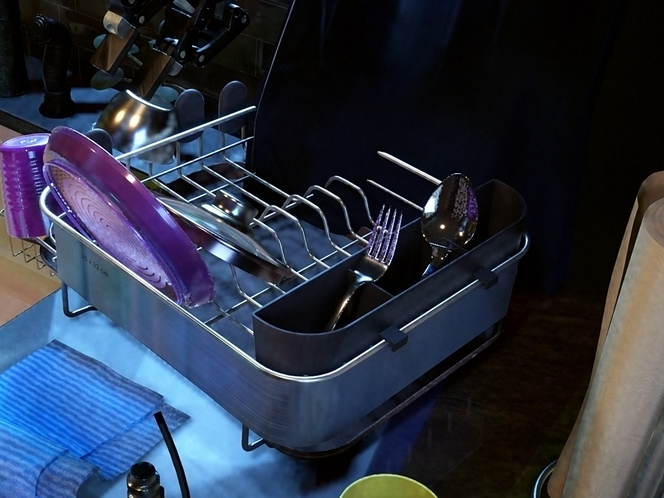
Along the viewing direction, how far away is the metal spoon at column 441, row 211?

~84.4 cm

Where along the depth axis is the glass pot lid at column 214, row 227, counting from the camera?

~85.5 cm

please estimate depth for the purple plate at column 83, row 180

~72.5 cm

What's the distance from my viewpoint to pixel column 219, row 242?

~83.6 cm

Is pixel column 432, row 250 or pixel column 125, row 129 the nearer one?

pixel column 432, row 250

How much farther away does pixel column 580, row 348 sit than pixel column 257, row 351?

~23.2 cm

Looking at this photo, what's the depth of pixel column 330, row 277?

~77.8 cm

